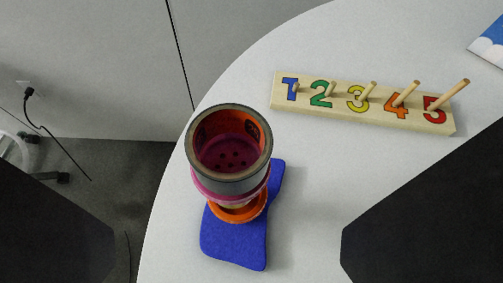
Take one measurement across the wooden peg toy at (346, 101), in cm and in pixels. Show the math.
Actual size ≈ 21.9 cm
Opposite edges: (270, 99), (450, 106)
Size in pixels = √((450 − 270)² + (106 − 99)²) = 180 px
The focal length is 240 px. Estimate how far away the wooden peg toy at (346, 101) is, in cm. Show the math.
Depth = focal length × actual size / size in pixels = 240 × 21.9 / 180 = 29.2 cm
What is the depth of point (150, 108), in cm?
118.5
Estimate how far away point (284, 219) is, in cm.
25.2
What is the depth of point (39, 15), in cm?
75.7
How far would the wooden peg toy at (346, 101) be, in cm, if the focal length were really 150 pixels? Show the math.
Depth = focal length × actual size / size in pixels = 150 × 21.9 / 180 = 18.2 cm
